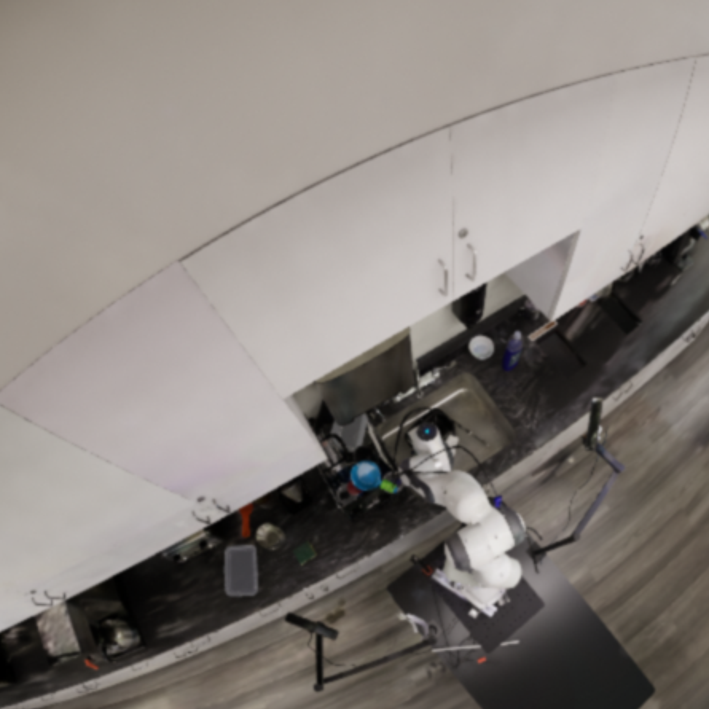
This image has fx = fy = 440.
Prompt: Say how far the wall cupboard door located at (397, 250) is from point (5, 456). In meters, please. Round it.
Response: Roughly 0.87 m in a straight line.

Prompt: How long would a straight line from point (615, 343) to point (250, 698) be? In meters, please. Round it.
Response: approx 2.90 m

Prompt: How far from point (220, 123) is point (35, 579)? In meters, please. Round it.
Response: The distance is about 1.47 m.

Prompt: Judging from the image, how far is point (489, 700) from point (438, 467)? In meters, please. Round it.
Response: Roughly 1.03 m in a straight line.

